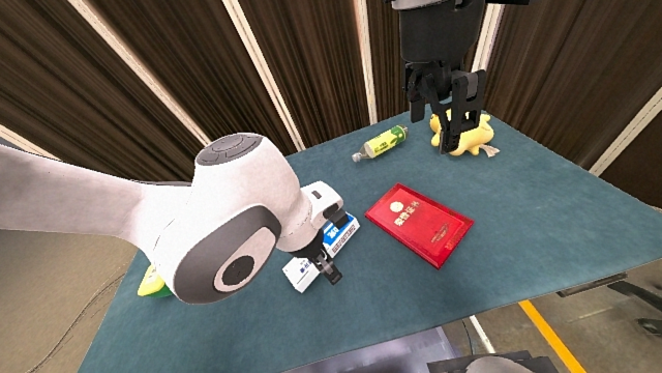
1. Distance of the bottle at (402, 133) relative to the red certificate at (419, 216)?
32.0 cm.
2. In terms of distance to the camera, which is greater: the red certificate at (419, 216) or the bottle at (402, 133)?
The bottle.
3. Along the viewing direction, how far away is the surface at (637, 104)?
77.1 cm.
